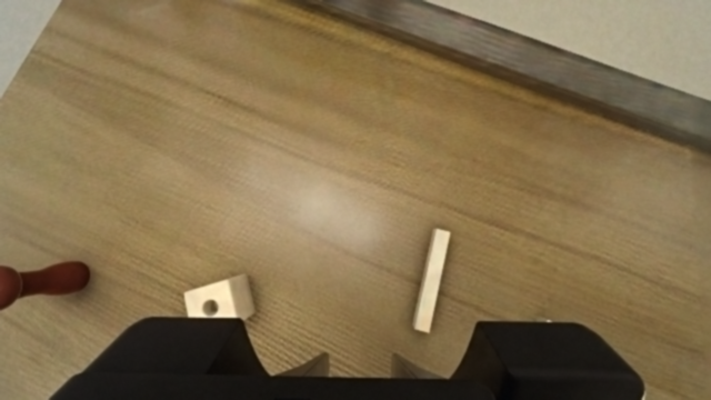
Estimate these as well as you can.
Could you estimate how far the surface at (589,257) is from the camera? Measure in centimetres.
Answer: 19.3
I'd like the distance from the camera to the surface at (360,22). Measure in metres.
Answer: 0.236
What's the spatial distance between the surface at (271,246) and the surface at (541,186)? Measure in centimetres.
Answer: 20.5
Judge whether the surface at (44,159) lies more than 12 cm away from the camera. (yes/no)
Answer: yes
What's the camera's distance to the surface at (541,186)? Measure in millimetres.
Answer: 202
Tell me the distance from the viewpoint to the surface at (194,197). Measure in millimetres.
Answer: 212
